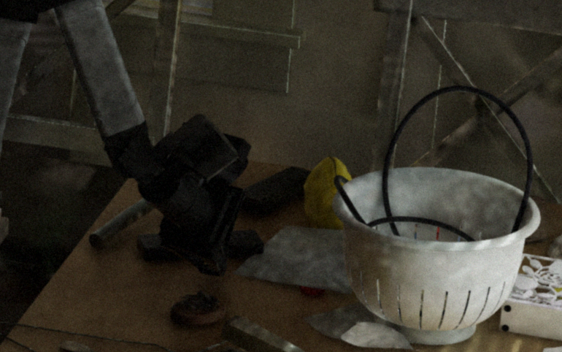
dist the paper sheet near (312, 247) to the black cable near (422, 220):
0.2 m
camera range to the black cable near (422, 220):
3.0 m
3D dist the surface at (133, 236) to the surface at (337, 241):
0.3 m
